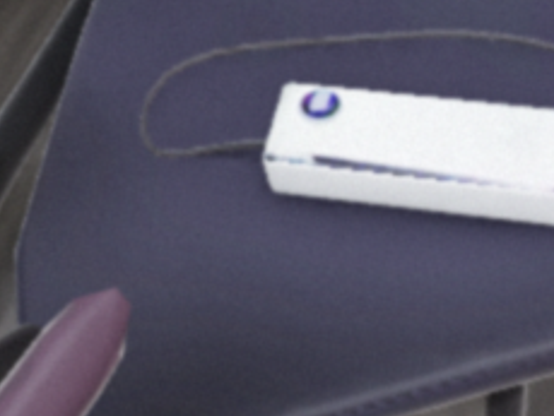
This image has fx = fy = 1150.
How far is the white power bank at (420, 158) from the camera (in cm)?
59.0
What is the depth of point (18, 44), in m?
1.26
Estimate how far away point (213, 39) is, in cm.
66.7
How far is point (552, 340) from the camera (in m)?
0.54
